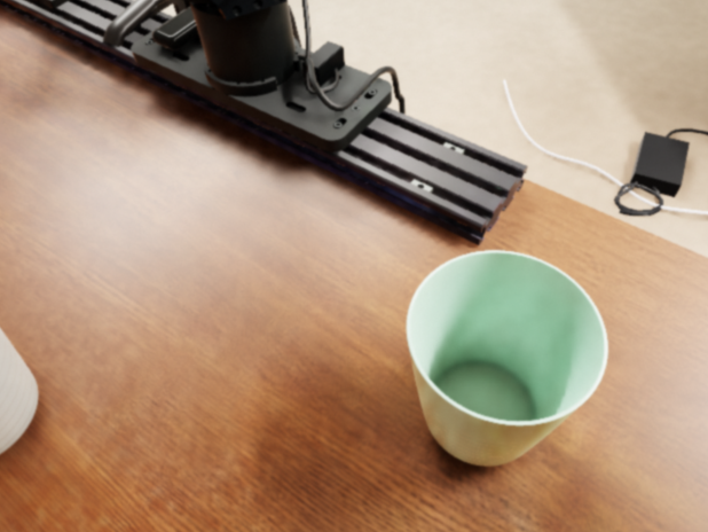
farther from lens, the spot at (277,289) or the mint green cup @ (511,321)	spot at (277,289)
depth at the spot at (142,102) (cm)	45.5
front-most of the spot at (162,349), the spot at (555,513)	spot at (555,513)
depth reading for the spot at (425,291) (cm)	24.6
